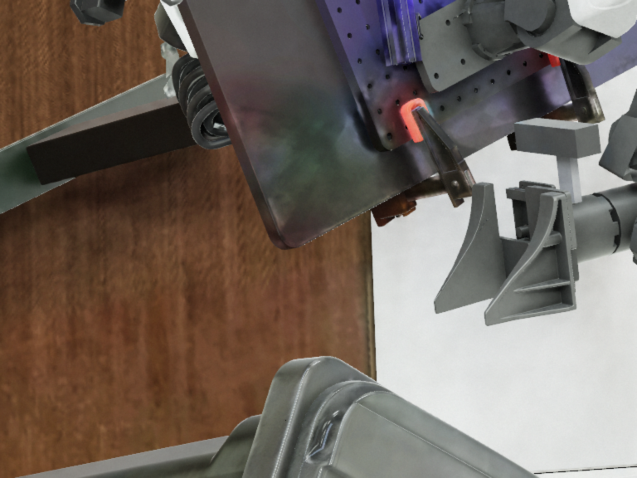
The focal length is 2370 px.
### What is the distance between point [283, 66] and point [20, 470], measured point to point? Give it in meters. Just the number.
0.88

### I'm wondering how far point [12, 69] is from point [46, 275]. Give it in meters. Just the number.
0.26

### What's the camera depth reading for point [26, 127]? Give it in meters. Just the number.
2.92

### Which one is deeper in the image, point [20, 470] or point [283, 66]?
point [20, 470]

### Please identify which of point [252, 7] and point [46, 275] is nearest the camera.
point [252, 7]

### What distance separates point [12, 69] from the camera? Give it in meters. Just the number.
2.92

### Need depth of point [42, 38] from the camera. Give it in meters. Just the number.
2.95

### how far away is point [42, 38] from point [252, 7]
Give it in meters. Just the number.
0.85

